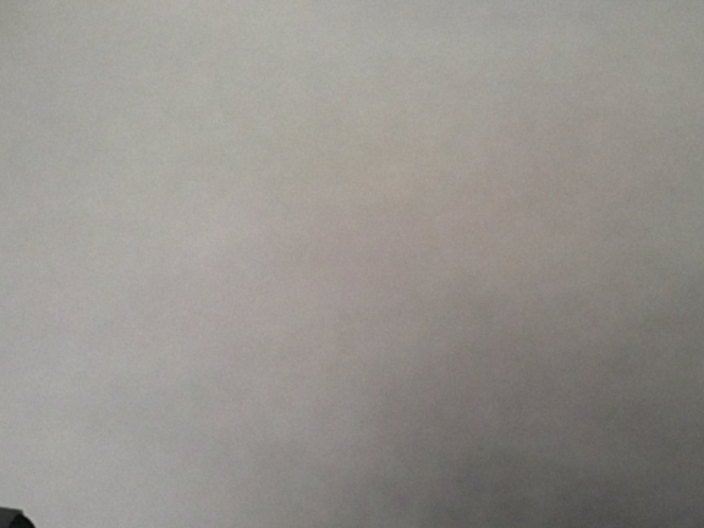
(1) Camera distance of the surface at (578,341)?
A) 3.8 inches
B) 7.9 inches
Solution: B
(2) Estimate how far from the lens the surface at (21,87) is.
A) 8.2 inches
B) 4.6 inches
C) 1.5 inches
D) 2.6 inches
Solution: A
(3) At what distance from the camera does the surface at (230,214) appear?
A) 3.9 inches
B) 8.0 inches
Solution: B
